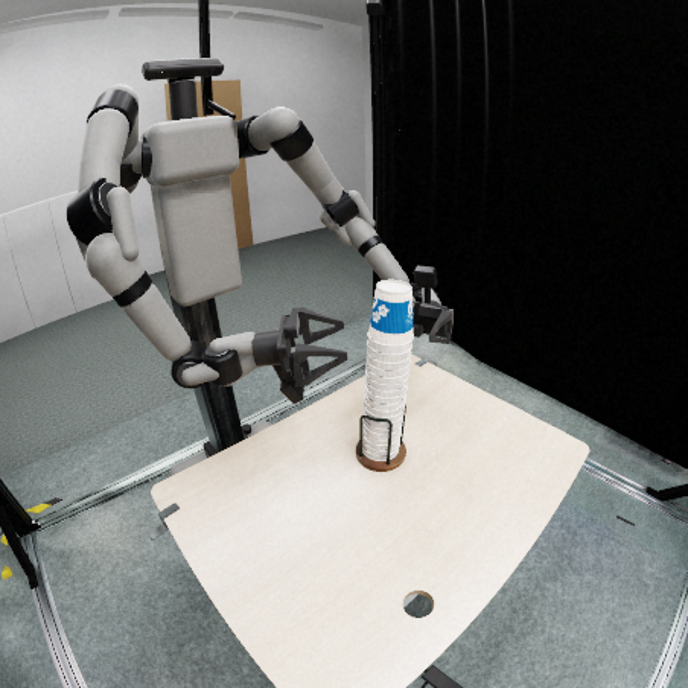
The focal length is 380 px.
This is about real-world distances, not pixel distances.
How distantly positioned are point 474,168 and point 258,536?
1.916 metres

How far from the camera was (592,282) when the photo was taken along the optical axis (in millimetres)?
1447

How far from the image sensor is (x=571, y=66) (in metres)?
1.105

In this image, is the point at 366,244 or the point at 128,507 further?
the point at 128,507

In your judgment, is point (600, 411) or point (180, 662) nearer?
point (180, 662)

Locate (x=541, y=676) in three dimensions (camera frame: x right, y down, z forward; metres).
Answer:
(0.593, 0.993, 0.720)

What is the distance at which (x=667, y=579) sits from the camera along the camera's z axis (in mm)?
868

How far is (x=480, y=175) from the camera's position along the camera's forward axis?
177.1 centimetres

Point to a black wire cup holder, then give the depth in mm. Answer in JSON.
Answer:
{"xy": [376, 466], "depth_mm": 740}

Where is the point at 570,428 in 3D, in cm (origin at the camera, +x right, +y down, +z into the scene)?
(113.4, 42.8, 165.1)

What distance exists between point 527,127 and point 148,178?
62.22 inches

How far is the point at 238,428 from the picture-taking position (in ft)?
3.937

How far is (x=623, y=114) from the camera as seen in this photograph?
104.5cm

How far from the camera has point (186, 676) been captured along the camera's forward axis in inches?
29.81

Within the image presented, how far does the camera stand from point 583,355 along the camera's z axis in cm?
160.0

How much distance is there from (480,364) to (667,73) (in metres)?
1.835

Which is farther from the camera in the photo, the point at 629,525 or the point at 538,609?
the point at 629,525

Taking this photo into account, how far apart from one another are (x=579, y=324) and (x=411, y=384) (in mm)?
1113
